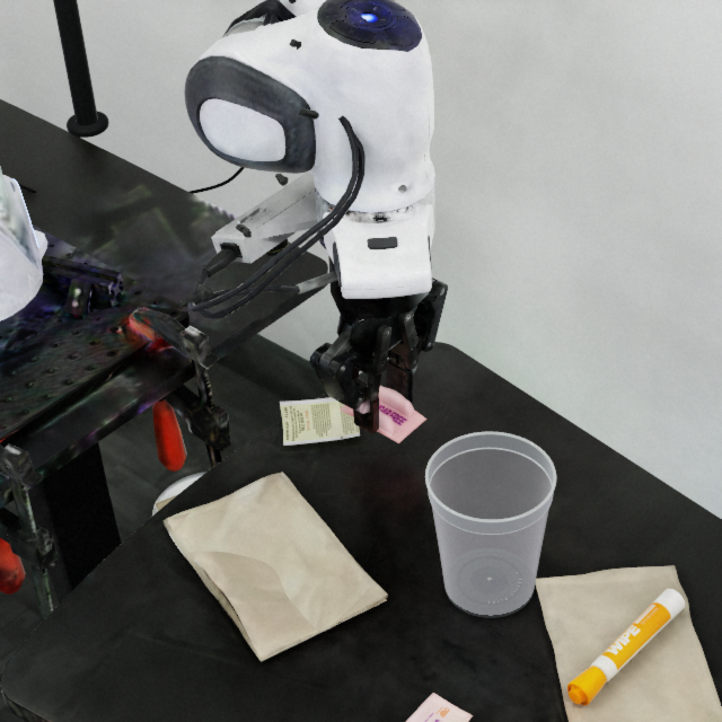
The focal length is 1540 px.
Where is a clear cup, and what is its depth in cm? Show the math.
Location: (480, 551)
Edges: (490, 432), (490, 617)
Size in pixels = 617 - 432 = 185 px
True size ≈ 13.6 cm
Depth = focal length × true size / size in pixels = 1540 × 13.6 / 185 = 113.2 cm
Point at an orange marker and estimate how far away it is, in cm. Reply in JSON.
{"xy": [646, 626], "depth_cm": 109.1}
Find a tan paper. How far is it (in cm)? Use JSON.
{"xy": [225, 570], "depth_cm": 116.6}
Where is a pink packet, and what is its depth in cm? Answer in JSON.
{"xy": [399, 408], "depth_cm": 125.1}
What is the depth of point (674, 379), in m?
2.137
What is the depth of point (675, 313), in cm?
206.9
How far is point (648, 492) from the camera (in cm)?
122.3
